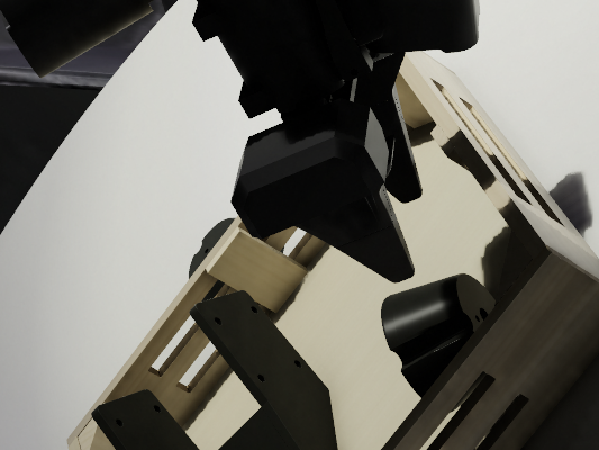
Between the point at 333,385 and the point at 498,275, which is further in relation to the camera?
the point at 333,385

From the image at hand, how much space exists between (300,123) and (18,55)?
84.0cm

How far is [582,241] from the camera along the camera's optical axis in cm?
104.3

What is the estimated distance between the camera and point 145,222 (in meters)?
1.478

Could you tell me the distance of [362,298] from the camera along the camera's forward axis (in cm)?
118.7

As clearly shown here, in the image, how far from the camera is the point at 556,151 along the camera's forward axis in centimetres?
110.8

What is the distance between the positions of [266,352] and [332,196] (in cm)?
26.2

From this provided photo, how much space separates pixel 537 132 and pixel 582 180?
63 millimetres

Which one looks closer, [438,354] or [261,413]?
[438,354]

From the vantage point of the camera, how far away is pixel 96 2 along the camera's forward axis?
91.8 cm

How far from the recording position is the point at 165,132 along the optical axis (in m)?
1.526

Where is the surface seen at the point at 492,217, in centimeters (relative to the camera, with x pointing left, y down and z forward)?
(-9.7, -0.4, 112.1)

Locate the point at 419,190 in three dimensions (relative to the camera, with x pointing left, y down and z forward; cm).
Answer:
(-5.6, -1.6, 104.3)

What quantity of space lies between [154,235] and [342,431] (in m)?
0.353

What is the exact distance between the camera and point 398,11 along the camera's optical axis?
36.78 inches

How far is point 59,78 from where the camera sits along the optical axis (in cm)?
169.5

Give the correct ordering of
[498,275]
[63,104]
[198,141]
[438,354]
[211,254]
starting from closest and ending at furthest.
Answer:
[438,354]
[498,275]
[211,254]
[198,141]
[63,104]

